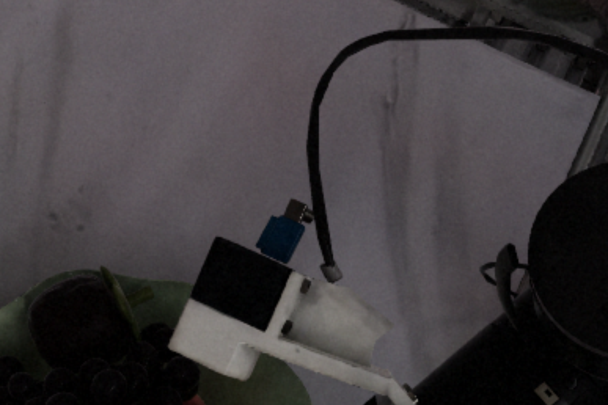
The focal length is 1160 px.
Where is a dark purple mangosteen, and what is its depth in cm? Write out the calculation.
Pixel: (106, 332)
Opposite edges: (33, 342), (153, 297)
Apparent size = sqrt((153 - 33)^2 + (342 - 297)^2) = 128 px
Physical size: about 7.0 cm
Distance = focal length * physical size / apparent size = 1160 * 7.0 / 128 = 63.4 cm
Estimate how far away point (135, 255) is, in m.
0.727
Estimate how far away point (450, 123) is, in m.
0.787
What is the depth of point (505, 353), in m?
0.398
